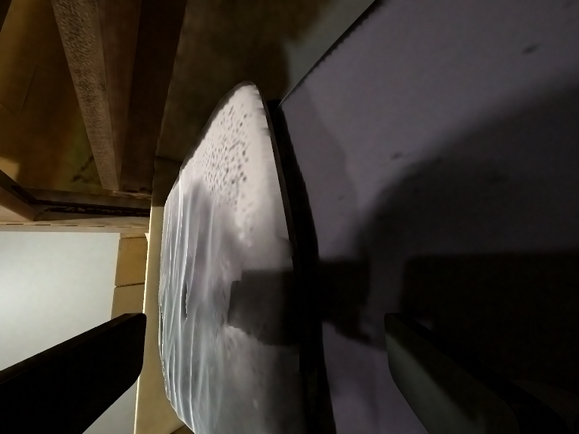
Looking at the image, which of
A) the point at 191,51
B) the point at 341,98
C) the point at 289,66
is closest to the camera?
the point at 341,98

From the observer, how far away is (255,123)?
0.348 ft

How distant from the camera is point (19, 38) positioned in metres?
0.31

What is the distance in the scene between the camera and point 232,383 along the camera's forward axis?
0.08 metres

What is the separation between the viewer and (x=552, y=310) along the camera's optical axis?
4.9 centimetres

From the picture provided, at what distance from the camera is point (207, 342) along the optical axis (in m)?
0.11

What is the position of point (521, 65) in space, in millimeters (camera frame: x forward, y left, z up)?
(61, -81, 53)

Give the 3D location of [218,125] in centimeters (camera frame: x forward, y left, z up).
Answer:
(13.5, 5.6, 7.1)

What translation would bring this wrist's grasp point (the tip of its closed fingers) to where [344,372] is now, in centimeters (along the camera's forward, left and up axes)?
(0.9, -3.5, -2.7)

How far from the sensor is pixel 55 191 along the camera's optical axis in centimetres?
28.6

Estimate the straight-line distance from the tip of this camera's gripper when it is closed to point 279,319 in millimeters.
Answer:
5

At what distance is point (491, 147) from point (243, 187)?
0.11 metres

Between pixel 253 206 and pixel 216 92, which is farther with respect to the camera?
pixel 216 92

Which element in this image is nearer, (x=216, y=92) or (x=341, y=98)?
(x=341, y=98)

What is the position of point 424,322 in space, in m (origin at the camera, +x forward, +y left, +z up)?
(0.066, -0.051, -0.040)

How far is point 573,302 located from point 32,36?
71.5 centimetres

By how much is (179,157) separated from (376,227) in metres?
0.40

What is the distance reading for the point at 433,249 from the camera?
68mm

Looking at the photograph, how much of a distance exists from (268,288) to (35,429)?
62 millimetres

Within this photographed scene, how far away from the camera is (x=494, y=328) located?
55mm

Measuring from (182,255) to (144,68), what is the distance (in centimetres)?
46.7

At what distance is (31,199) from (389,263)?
1.533 ft

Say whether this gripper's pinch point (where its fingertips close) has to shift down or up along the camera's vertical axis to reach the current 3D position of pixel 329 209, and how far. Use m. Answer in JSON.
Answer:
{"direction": "up", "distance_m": 0.052}

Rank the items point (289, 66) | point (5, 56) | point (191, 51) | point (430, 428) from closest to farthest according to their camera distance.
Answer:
point (430, 428), point (191, 51), point (289, 66), point (5, 56)

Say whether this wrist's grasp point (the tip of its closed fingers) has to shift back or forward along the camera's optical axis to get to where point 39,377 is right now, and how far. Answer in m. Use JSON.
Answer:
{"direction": "back", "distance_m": 0.039}

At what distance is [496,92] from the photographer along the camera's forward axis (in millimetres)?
64

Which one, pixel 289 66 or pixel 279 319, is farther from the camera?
pixel 289 66
